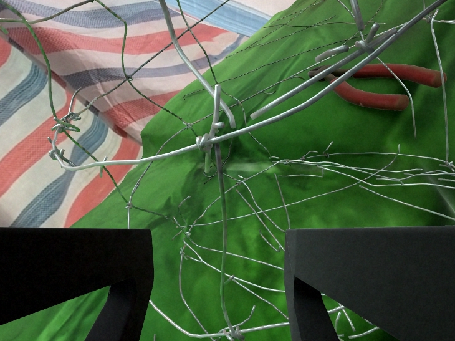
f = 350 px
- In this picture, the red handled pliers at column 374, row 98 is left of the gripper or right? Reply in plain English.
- In this image, the red handled pliers at column 374, row 98 sits on the gripper's right.
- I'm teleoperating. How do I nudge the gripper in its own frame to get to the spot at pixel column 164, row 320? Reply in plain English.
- Using the gripper's own axes, the move from the fingertips to the spot at pixel column 164, row 320 is 50 mm to the left, 121 mm down and 145 mm forward.
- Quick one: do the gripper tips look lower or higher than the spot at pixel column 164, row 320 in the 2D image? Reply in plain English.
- In the 2D image, the gripper tips appear higher than the spot at pixel column 164, row 320.
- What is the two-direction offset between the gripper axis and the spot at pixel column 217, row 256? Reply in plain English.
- Getting the TCP in line with the spot at pixel column 217, row 256 takes 14 mm to the left and 92 mm down.
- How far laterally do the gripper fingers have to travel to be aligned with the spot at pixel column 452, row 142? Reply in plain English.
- Lining my fingers up with the spot at pixel column 452, row 142 takes a sideways move of 217 mm to the right.
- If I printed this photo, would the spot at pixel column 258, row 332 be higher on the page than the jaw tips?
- No.
